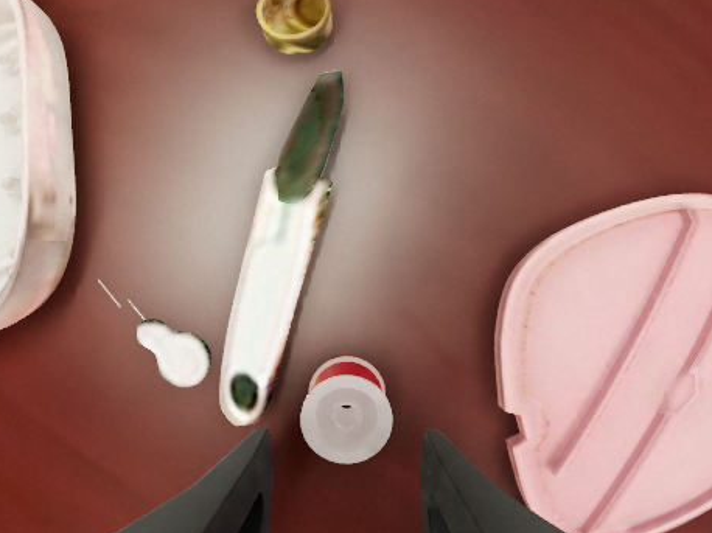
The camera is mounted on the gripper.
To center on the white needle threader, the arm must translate left.
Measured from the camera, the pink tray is fifteen centimetres away.
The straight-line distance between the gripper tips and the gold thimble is thirteen centimetres.
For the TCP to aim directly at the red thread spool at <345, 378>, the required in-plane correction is zero centimetres left and one centimetre up.
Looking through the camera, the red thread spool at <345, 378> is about twelve centimetres away.
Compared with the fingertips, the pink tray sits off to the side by eight centimetres right.
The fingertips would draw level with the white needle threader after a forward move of four centimetres.
